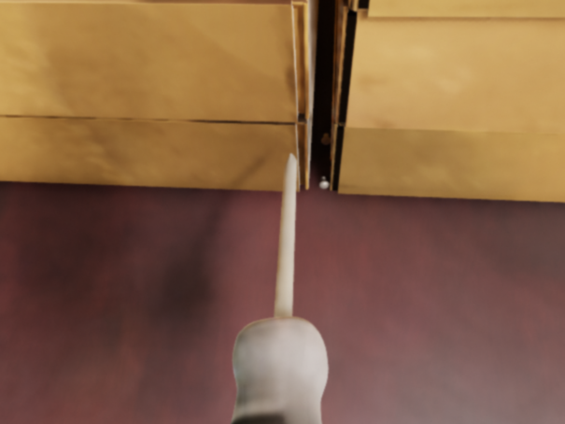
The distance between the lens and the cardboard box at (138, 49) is 7 inches.
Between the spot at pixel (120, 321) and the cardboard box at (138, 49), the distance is 5 inches.
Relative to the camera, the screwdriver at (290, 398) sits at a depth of 4 inches.
